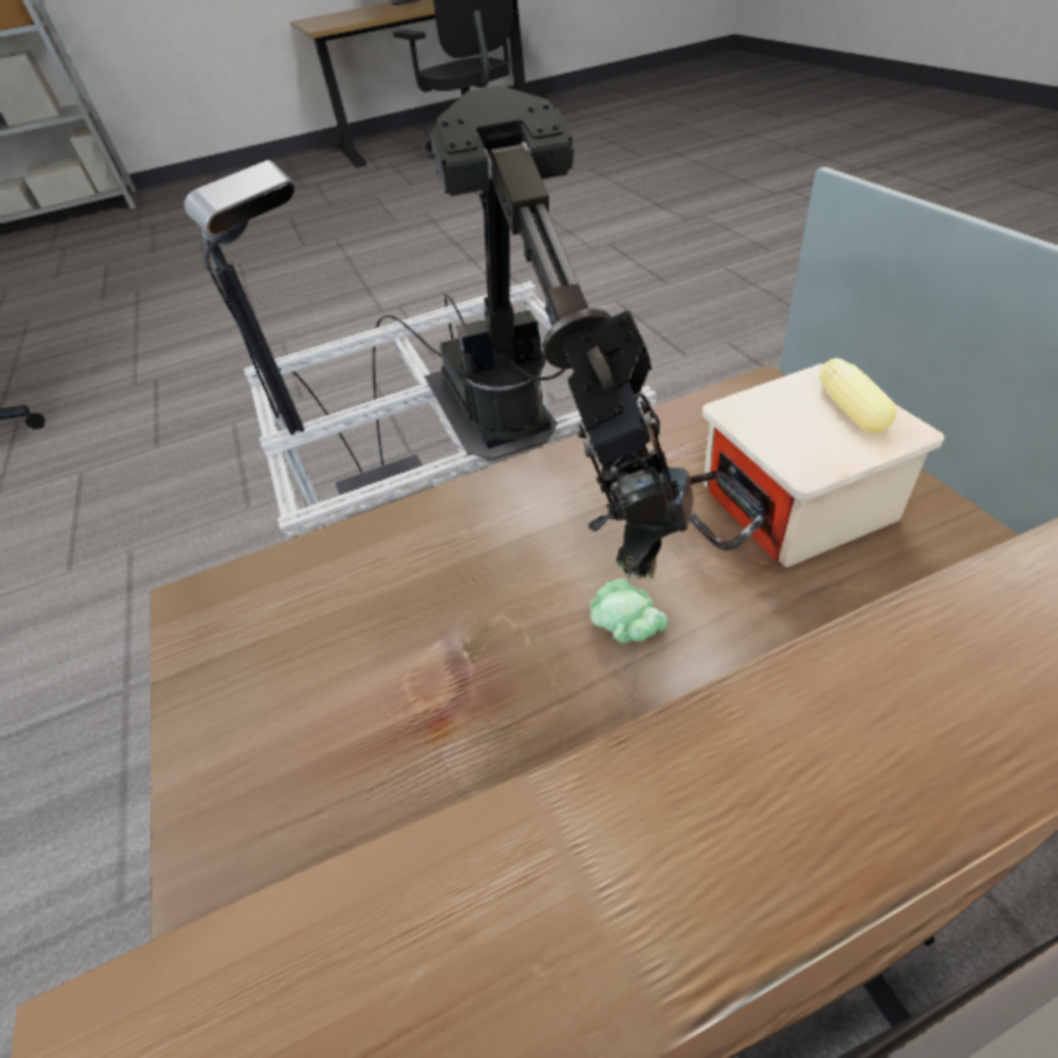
Planning a pinch grasp on the green toy grapes: how wide is it? (in cm) Answer: About 6.0 cm.
The yellow toy corn — depth? (in cm) Answer: About 57.9 cm.
Distance of the green toy grapes near (637, 610) relative to the white drawer box near (764, 470)? (in cm) Answer: About 17.0 cm.
Find the depth of the green toy grapes. (in cm) Answer: About 55.8 cm.
